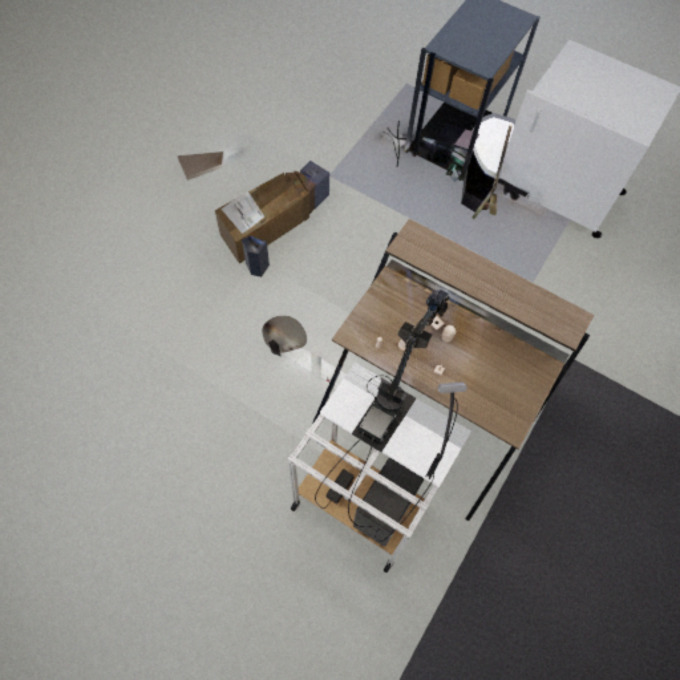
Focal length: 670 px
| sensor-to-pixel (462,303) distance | 2.66 meters |
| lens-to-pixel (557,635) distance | 2.78 meters |
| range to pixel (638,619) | 2.82 meters |
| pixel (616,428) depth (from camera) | 3.20 meters |
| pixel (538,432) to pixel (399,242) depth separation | 0.56 meters |
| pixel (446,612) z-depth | 2.81 meters |
